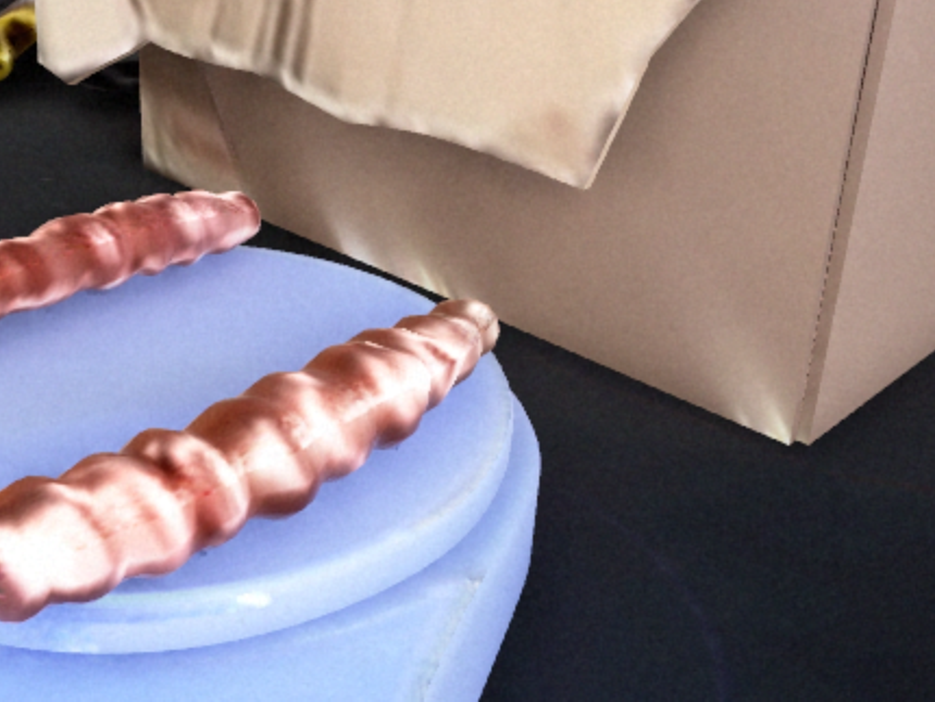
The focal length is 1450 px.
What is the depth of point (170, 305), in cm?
31.2
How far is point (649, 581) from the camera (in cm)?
30.3
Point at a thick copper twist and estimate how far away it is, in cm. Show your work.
Location: (192, 474)
Opposite edges: (200, 413), (247, 521)
Apparent size = sqrt((247 - 200)^2 + (521 - 413)^2) = 118 px
Physical size: about 1.9 cm
Depth = focal length * physical size / apparent size = 1450 * 1.9 / 118 = 23.3 cm
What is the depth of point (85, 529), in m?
0.210
